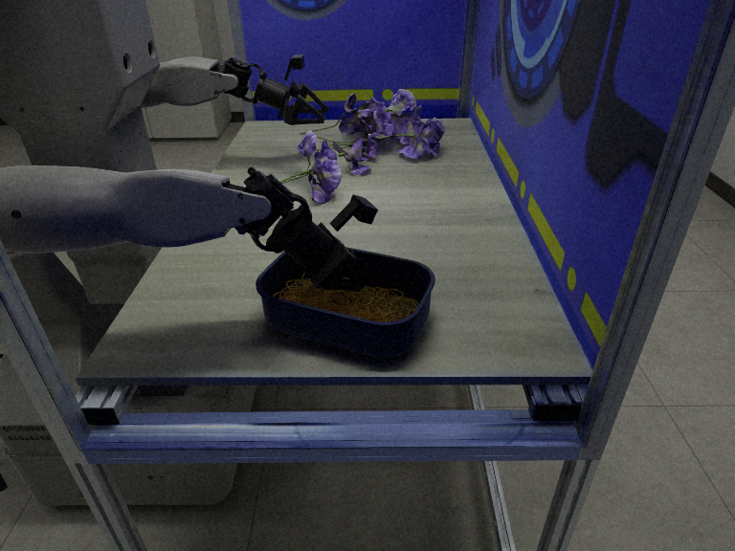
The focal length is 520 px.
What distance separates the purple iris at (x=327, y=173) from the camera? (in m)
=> 1.12 m
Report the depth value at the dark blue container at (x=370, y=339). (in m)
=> 0.70 m
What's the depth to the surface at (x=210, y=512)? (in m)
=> 1.33 m
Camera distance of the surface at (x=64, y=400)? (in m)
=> 0.62 m
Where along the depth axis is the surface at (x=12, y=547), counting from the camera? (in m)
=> 1.26 m
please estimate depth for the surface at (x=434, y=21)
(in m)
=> 1.52 m
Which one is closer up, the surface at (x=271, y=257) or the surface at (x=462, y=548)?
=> The surface at (x=271, y=257)
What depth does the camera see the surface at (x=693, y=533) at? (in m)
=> 1.26 m
